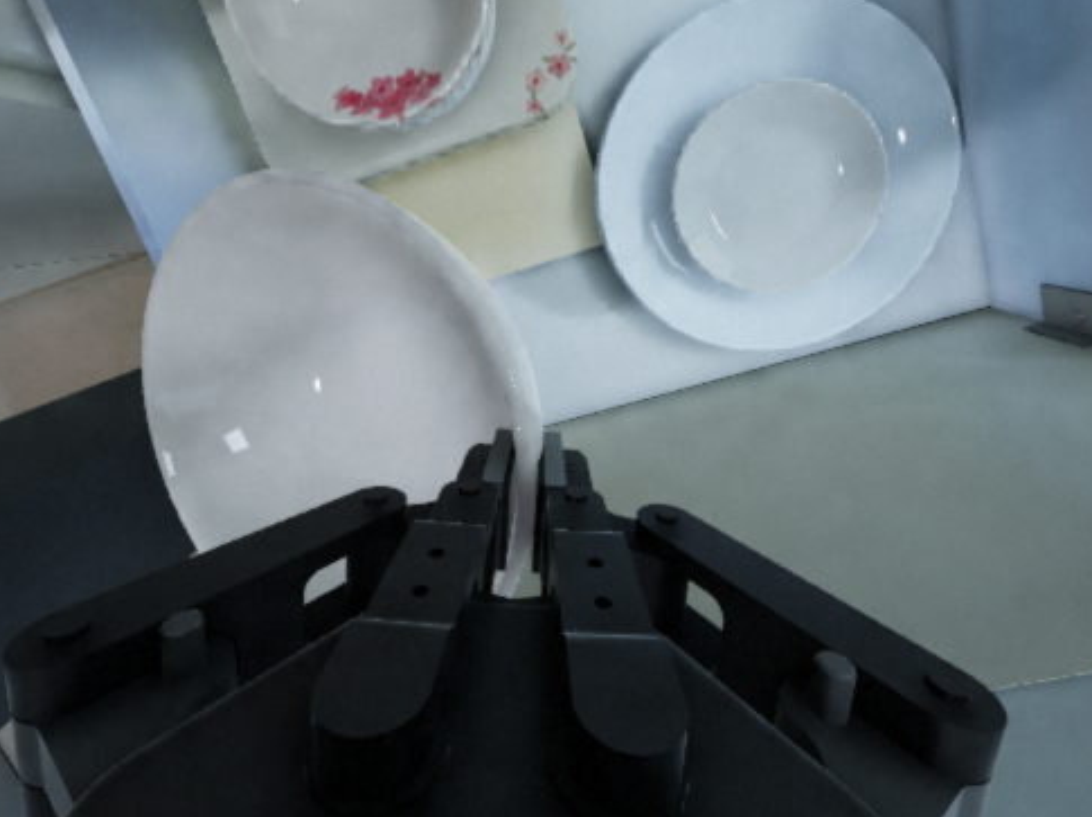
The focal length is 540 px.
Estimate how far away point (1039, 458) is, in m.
0.26
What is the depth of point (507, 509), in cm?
12.1
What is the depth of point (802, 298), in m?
0.43
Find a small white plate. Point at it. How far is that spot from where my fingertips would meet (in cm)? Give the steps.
Where the fingertips would meet: pixel (525, 473), depth ≈ 15.2 cm
Small white plate: pixel (773, 219), depth ≈ 40.9 cm
Forward = object depth - fingertip depth = 40.9 - 15.2 = 25.7 cm
Right of the fingertips ≈ 18.2 cm
Down from the fingertips ≈ -12.6 cm
Total distance = sqrt(forward^2 + right^2 + down^2) = sqrt(25.7^2 + 18.2^2 + (-12.6)^2) = 33.9 cm
